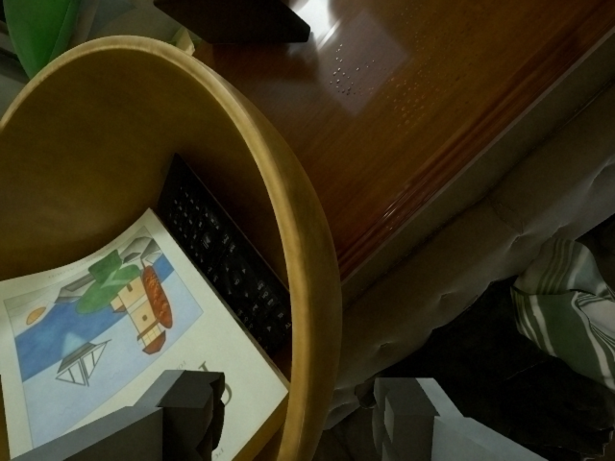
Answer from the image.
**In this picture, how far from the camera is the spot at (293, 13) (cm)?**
23.2 cm

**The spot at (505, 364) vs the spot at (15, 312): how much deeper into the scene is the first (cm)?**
41.1 cm

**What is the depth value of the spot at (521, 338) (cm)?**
61.7 cm

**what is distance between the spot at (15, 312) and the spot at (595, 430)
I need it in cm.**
85.9 cm

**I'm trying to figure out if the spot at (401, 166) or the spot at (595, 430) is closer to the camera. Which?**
the spot at (401, 166)

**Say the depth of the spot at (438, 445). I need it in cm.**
6.2 cm

